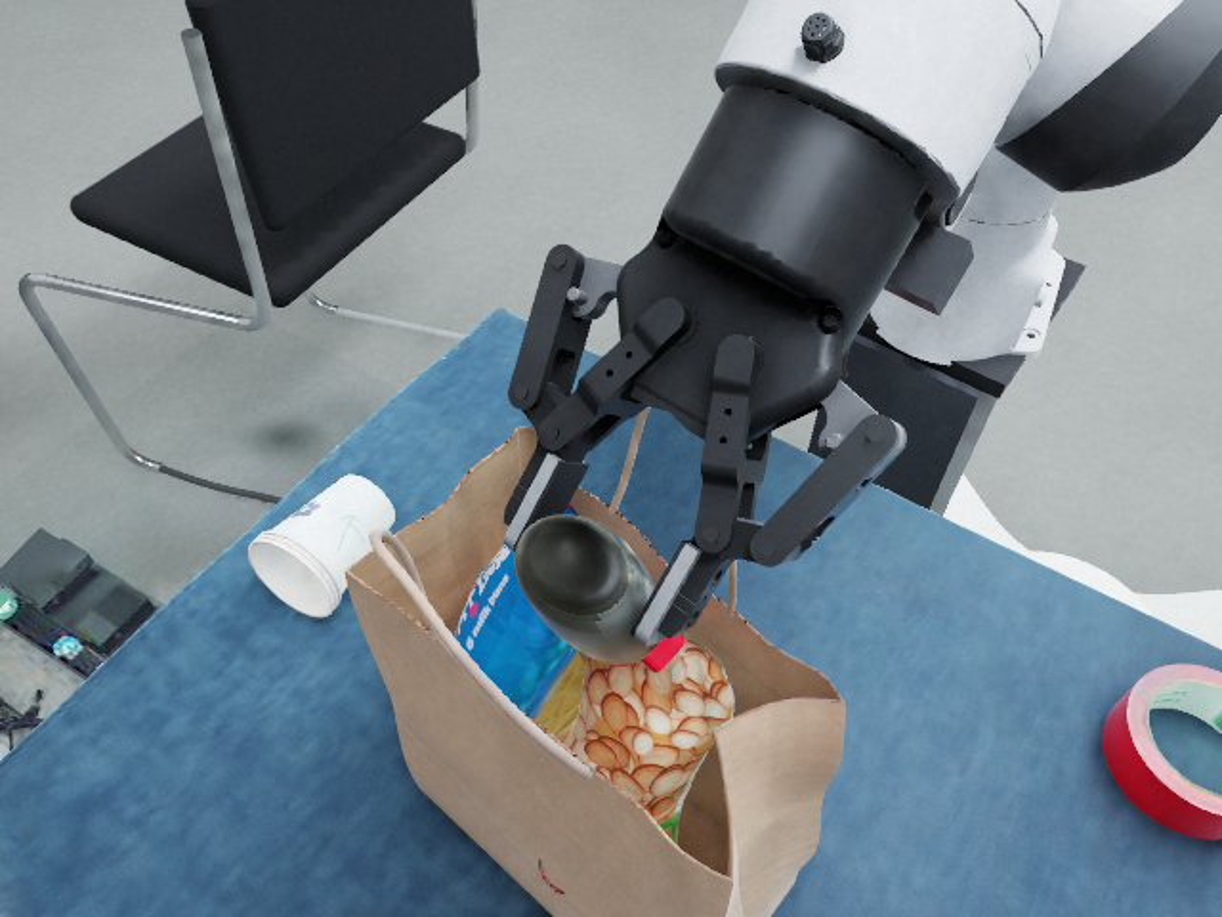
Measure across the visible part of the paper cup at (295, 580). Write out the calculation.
Actual size ≈ 7.4 cm
Opposite edges: (250, 543), (332, 611)
Size in the image = √((332 − 250)² + (611 − 543)²) = 107 px
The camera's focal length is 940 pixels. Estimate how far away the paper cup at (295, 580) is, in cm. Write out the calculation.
Distance = focal length × actual size / size in the image = 940 × 7.4 / 107 = 65.0 cm
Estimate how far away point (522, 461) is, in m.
0.473
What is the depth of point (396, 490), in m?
0.762
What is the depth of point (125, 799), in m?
0.603
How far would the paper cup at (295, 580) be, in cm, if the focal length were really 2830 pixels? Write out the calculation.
Distance = focal length × actual size / size in the image = 2830 × 7.4 / 107 = 195.7 cm
